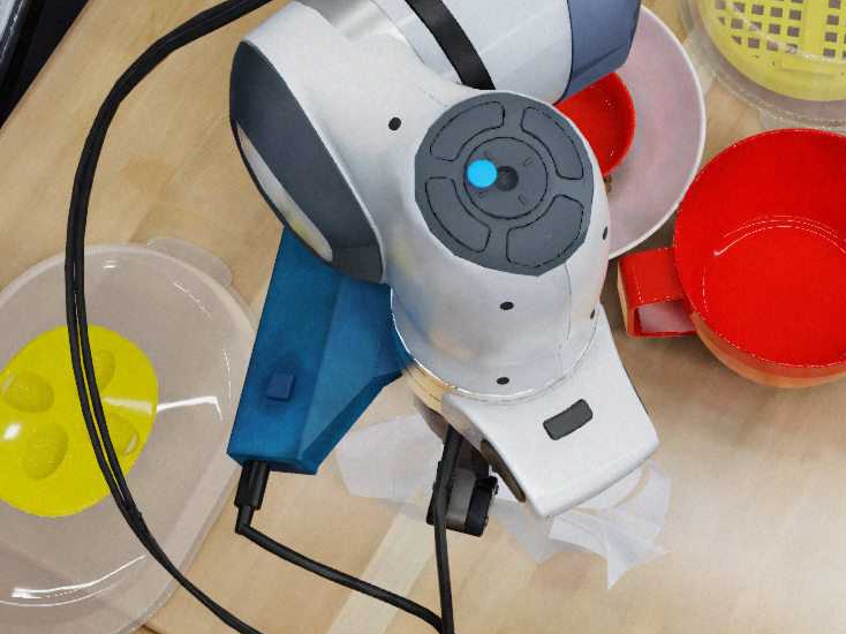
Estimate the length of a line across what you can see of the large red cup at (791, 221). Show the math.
True size ≈ 14.0 cm
Opposite edges: (736, 372), (824, 131)
Apparent size = √((824 − 736)² + (372 − 131)²) = 257 px
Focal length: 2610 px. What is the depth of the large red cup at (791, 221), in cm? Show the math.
Depth = focal length × true size ÷ apparent size = 2610 × 14.0 ÷ 257 = 142.2 cm
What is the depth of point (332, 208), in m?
1.025
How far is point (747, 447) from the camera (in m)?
1.424
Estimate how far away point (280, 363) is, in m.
1.140
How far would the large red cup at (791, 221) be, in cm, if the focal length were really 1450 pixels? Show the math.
Depth = focal length × true size ÷ apparent size = 1450 × 14.0 ÷ 257 = 79.0 cm
